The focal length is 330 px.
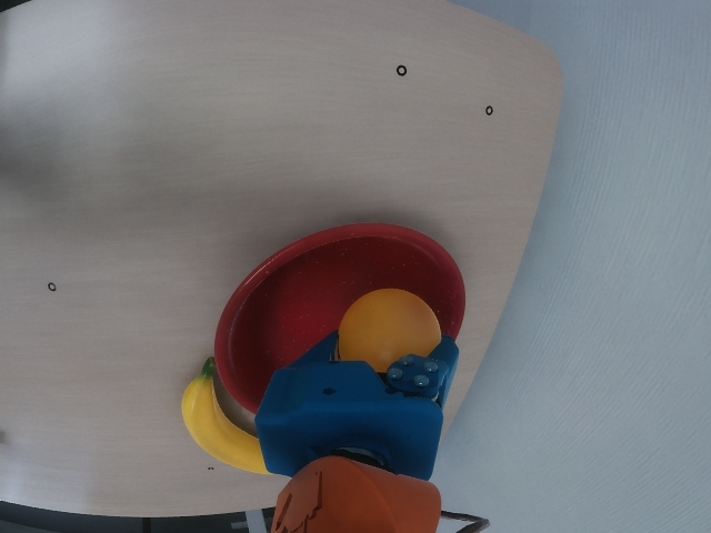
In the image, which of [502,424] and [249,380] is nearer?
[249,380]

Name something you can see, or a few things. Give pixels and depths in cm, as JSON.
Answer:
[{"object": "yellow banana", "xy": [227, 448], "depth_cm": 24.3}]

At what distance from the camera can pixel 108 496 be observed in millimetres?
287

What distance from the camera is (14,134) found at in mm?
109

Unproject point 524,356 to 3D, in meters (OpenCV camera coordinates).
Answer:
(0.199, 0.106, 0.347)

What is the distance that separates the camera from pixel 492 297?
310mm

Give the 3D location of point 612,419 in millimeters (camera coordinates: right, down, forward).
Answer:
(245, 146, 227)

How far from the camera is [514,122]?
0.721ft

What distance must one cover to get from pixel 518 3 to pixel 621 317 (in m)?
0.356

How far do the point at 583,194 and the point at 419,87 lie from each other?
19.5 centimetres

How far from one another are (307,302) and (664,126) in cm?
31.8

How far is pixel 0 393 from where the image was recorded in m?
0.170

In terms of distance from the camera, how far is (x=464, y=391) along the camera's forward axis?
1.280 feet

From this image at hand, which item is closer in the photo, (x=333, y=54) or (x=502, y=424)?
(x=333, y=54)

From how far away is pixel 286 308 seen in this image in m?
0.231

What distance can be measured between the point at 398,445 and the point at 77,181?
0.211 meters

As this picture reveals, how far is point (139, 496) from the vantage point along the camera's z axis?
0.995ft
